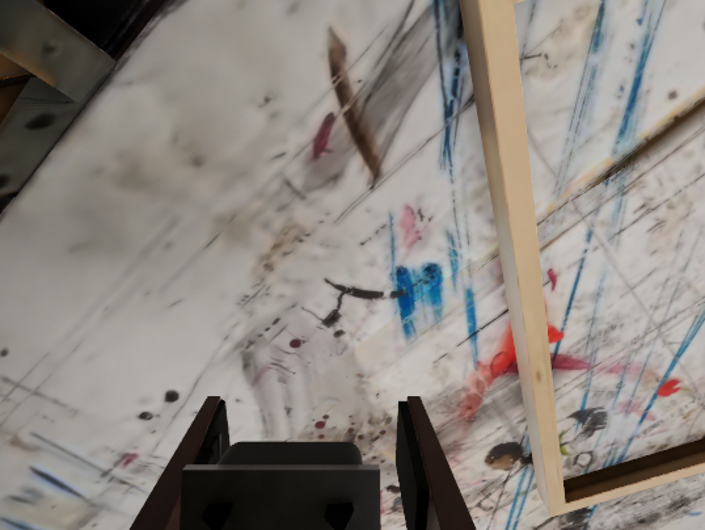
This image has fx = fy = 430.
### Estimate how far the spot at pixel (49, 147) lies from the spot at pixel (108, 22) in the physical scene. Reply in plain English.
It's about 5.4 centimetres.

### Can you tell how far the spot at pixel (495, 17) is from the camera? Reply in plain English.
Maybe 14.7 centimetres.

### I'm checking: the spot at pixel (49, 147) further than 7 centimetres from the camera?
yes

